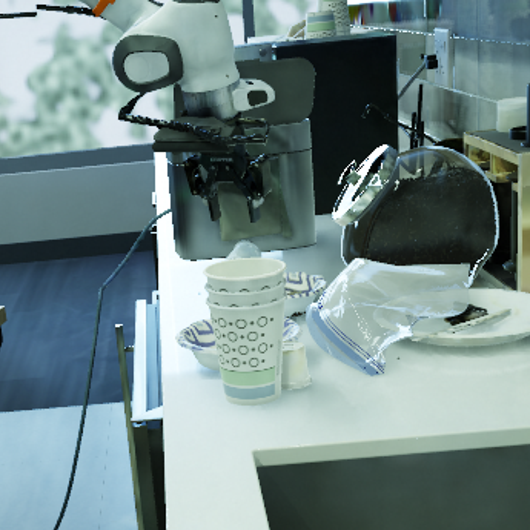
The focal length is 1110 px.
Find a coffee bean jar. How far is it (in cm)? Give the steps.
Location: (433, 217)
Edges: (370, 202), (499, 223)
Size in the image = √((499 − 370)² + (223 − 202)²) = 131 px
Real size ≈ 17.8 cm
Depth = focal length × real size / size in the image = 1110 × 17.8 / 131 = 150.8 cm
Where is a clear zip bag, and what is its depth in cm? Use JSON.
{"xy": [358, 303], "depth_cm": 131.7}
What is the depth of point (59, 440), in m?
3.54
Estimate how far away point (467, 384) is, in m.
1.20
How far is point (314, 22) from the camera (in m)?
2.48
